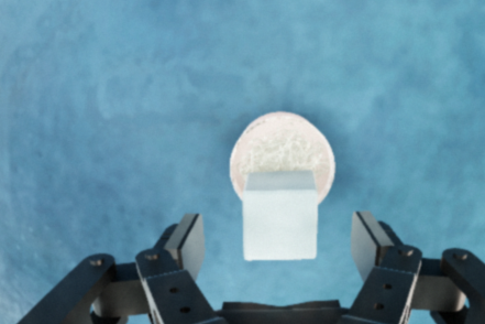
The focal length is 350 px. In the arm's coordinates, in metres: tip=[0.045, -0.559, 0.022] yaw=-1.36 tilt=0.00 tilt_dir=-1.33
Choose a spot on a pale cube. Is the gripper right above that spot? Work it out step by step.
Pale cube: pixel (291, 209)
Where the gripper would land: (277, 220)
Error right in the picture ≈ 0.007 m
Error up in the picture ≈ 0.005 m
Picture right, in the arm's axes = (cos(yaw), sin(yaw)) = (cos(-1.36), sin(-1.36)) = (0.209, -0.978)
Picture up, in the arm's axes = (-sin(yaw), cos(yaw)) = (0.978, 0.209)
Move = error right · picture right + error up · picture up = 0.007 · (0.209, -0.978) + 0.005 · (0.978, 0.209) = (0.006, -0.006) m
New position = tip + move = (0.045, -0.559) + (0.006, -0.006) = (0.051, -0.565) m
Length of the move = √(0.006² + (-0.006)²) = 0.008 m
Lined up (within 0.02 m)? 0.008 < 0.02, so yes
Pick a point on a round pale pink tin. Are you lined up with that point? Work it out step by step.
Round pale pink tin: pixel (288, 139)
Where the gripper would land: (277, 220)
Error right in the picture ≈ 0.008 m
Error up in the picture ≈ 0.033 m
Picture right, in the arm's axes = (cos(yaw), sin(yaw)) = (cos(-1.36), sin(-1.36)) = (0.209, -0.978)
Picture up, in the arm's axes = (-sin(yaw), cos(yaw)) = (0.978, 0.209)
Move = error right · picture right + error up · picture up = 0.008 · (0.209, -0.978) + 0.033 · (0.978, 0.209) = (0.034, -0.001) m
New position = tip + move = (0.045, -0.559) + (0.034, -0.001) = (0.079, -0.560) m
Length of the move = √(0.034² + (-0.001)²) = 0.034 m
Lined up (within 0.02 m)? 0.034 ≥ 0.02, so no
